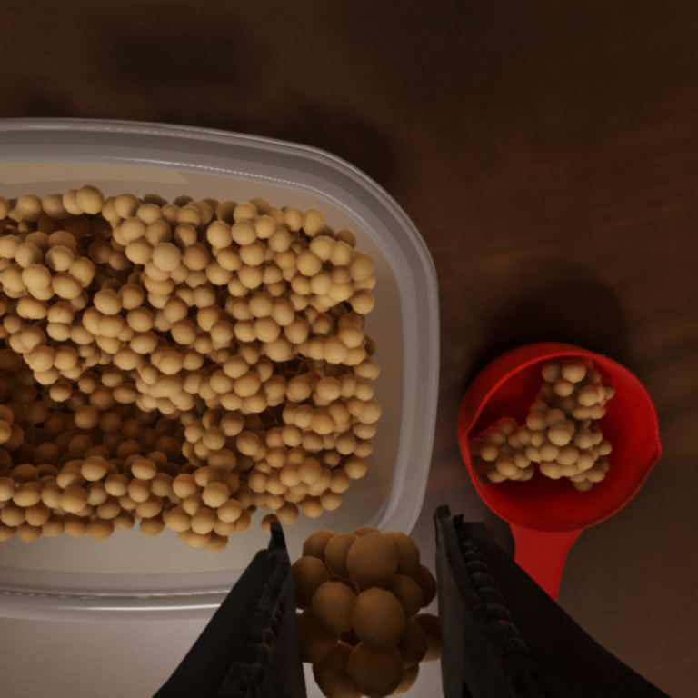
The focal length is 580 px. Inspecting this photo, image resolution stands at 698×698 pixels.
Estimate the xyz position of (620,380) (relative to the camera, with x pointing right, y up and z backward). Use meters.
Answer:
(0.094, -0.011, -0.202)

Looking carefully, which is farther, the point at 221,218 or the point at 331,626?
the point at 221,218

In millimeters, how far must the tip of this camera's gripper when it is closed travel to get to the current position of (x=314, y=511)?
80

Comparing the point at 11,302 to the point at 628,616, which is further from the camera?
the point at 628,616

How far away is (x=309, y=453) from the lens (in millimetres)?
168

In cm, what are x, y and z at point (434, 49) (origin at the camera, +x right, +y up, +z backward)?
(2.8, 9.8, -19.1)

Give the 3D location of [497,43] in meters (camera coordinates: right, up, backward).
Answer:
(0.049, 0.100, -0.191)

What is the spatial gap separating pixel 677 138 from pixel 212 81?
15.9 centimetres

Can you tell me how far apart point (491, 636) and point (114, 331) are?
5.24 inches

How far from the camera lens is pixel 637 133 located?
0.655 feet

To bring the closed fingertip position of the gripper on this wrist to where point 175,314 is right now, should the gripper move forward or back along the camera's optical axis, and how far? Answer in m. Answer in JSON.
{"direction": "forward", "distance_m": 0.069}

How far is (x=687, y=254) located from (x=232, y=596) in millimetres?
204

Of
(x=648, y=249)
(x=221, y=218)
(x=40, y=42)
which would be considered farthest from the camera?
(x=648, y=249)

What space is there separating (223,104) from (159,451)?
11.4cm

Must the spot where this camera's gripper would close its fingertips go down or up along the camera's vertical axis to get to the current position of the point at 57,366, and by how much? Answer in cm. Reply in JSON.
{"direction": "up", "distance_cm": 3.0}

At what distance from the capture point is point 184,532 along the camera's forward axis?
16.2 centimetres

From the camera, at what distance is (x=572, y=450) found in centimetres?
19.0

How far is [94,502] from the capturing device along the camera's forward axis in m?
0.163

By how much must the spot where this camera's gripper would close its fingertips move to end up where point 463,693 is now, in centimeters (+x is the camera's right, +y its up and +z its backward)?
(1.0, -0.3, 2.8)

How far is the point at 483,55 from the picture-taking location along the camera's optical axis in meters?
0.192

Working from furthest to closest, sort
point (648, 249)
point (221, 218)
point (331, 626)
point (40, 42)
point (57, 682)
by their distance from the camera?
point (57, 682), point (648, 249), point (40, 42), point (221, 218), point (331, 626)

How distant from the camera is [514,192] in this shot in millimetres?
203

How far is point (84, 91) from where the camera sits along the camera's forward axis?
7.49 inches

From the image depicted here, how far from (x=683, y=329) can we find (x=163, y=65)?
0.671ft

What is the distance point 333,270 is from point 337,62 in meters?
0.081

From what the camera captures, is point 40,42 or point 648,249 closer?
point 40,42

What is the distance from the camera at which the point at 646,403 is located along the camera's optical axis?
7.59 inches
